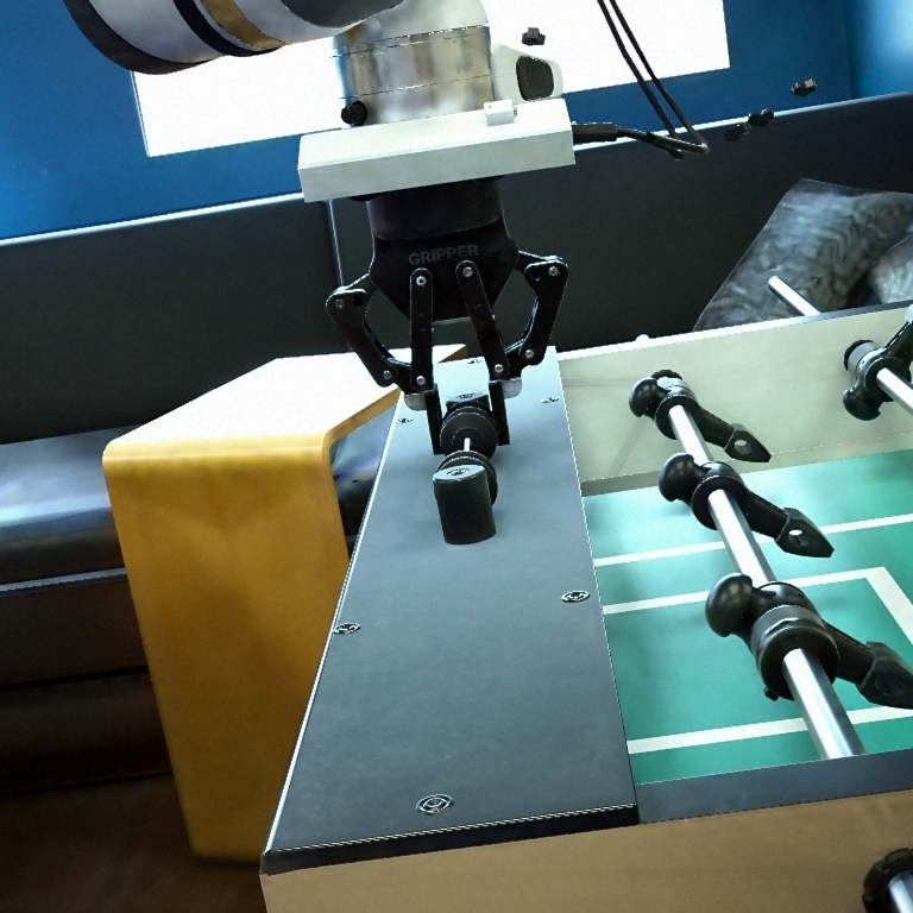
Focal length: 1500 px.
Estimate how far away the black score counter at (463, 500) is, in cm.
76.0
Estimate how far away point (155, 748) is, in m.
2.547
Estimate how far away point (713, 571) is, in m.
0.963
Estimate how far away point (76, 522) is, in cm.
243.9
